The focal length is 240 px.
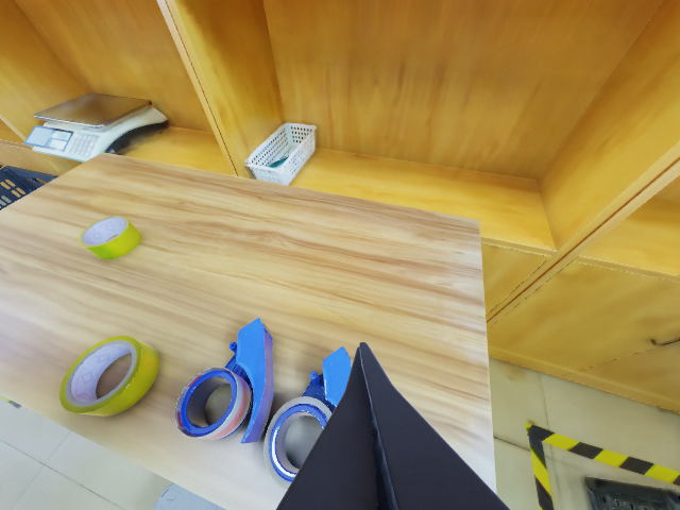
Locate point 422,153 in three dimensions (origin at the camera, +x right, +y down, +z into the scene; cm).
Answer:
(27.1, -33.4, 77.9)

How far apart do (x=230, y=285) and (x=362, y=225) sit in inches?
12.46

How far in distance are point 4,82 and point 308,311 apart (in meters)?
1.395

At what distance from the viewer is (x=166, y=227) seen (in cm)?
57.6

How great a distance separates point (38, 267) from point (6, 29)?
995 mm

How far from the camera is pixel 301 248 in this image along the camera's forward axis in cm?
52.6

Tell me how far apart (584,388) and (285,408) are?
134.9cm

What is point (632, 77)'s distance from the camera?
0.464 metres

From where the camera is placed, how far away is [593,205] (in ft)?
1.584

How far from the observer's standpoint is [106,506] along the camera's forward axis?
815 millimetres

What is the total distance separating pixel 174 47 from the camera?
76.8 cm

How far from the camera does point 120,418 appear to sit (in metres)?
0.339

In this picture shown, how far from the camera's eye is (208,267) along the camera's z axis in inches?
19.69

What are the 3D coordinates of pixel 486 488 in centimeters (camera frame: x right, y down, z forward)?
(2.5, 4.0, 4.0)

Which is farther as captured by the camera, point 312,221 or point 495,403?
point 495,403

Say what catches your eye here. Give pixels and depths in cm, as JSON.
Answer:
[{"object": "digital scale", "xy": [91, 131], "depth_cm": 83.3}, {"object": "white tape roll", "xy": [305, 398], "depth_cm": 31.3}, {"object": "white plastic basket", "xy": [284, 176], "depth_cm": 69.8}, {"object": "blue tape dispenser", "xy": [258, 353], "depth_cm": 32.9}, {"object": "yellow tape roll", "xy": [132, 238], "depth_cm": 52.8}]

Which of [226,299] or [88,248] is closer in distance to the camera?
[226,299]

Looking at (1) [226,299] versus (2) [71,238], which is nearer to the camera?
(1) [226,299]
